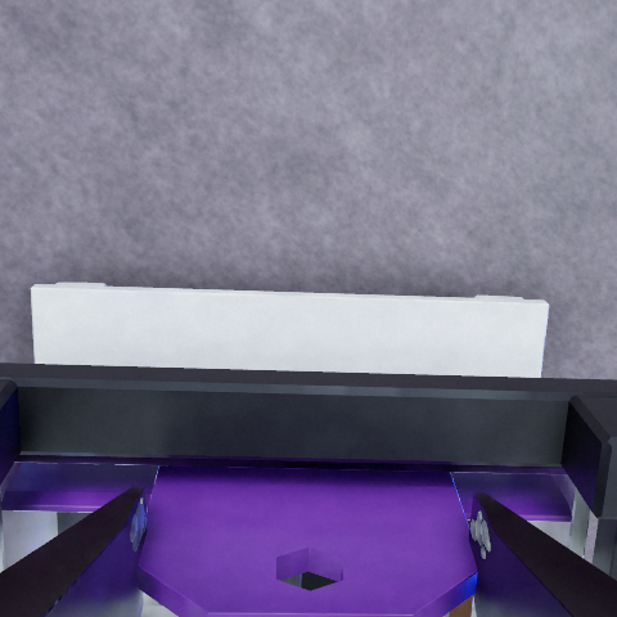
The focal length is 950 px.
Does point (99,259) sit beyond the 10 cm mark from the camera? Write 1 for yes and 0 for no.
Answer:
1
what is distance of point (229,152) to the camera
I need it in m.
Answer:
0.194 m, roughly.
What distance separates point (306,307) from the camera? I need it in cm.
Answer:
I'd say 18.0 cm.
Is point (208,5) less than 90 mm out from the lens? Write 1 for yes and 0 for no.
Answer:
0
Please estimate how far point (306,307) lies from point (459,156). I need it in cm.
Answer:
Roughly 4.7 cm in a straight line.
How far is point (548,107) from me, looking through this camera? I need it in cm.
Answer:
19.4 cm or so.
